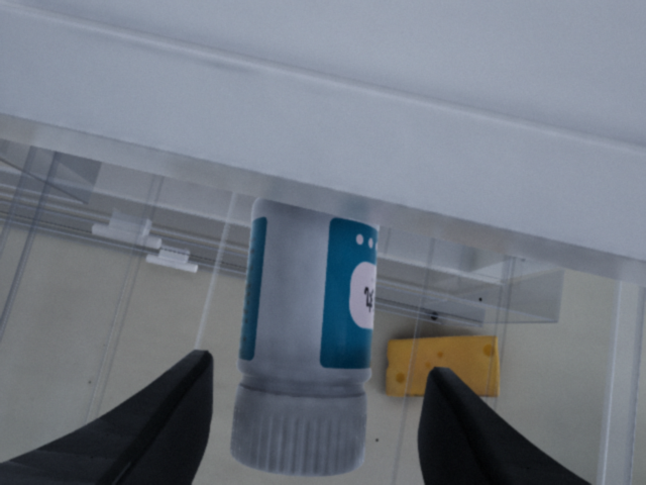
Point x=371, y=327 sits 129 mm from the camera.
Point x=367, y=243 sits 128 mm from the camera.
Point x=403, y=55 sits 90 mm from the camera.
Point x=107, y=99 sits 83 mm from the camera.
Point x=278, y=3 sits 90 mm from the camera.
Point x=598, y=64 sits 91 mm from the camera.
